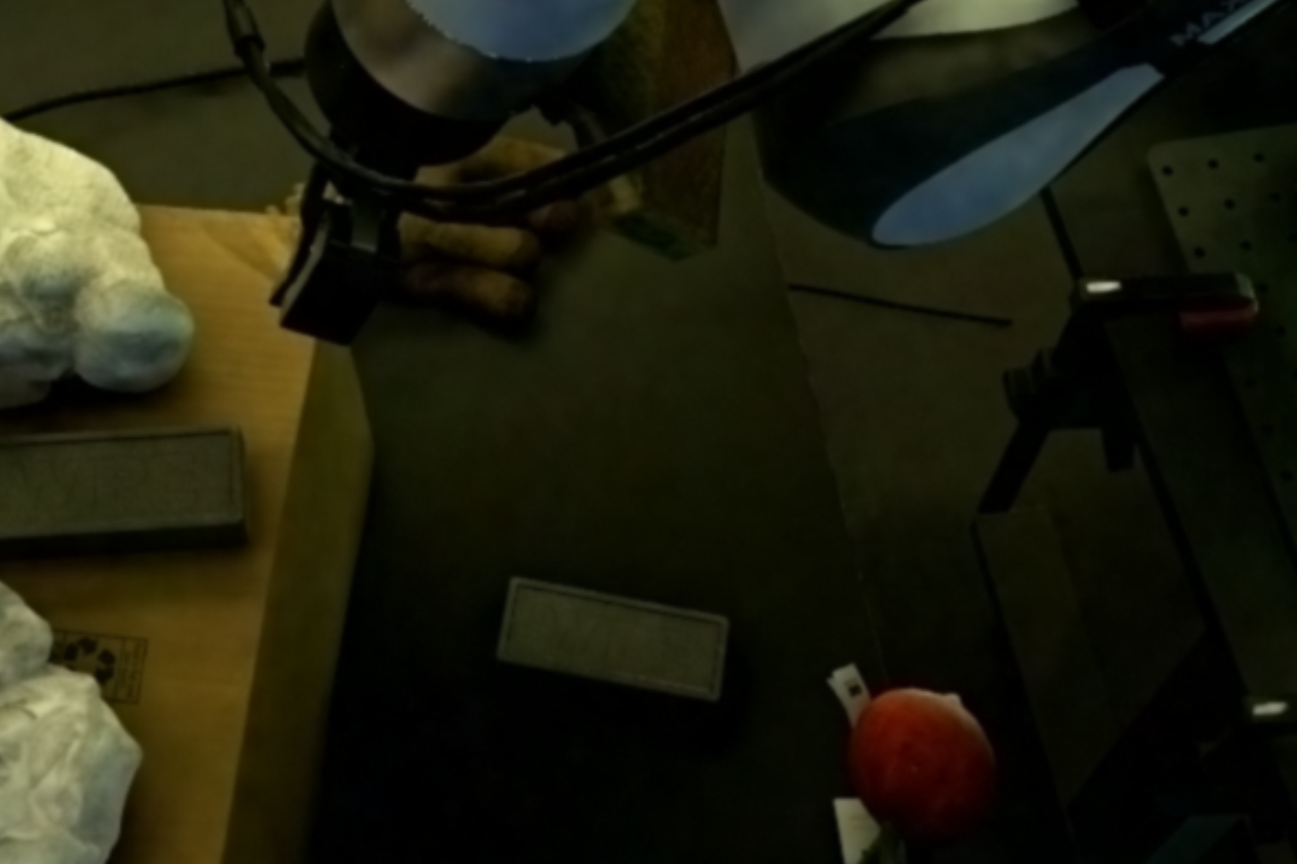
[request] Edge to edge, how wide is the grey long block @ x=611, y=652? A rough figure will do.
[reply] 5cm
[request] Figure out the length of the grey long block @ x=611, y=652. A rough figure will do.
[reply] 12cm
[request] How much distance separates the camera from the grey long block @ x=611, y=652? A rough figure will do.
[reply] 116cm
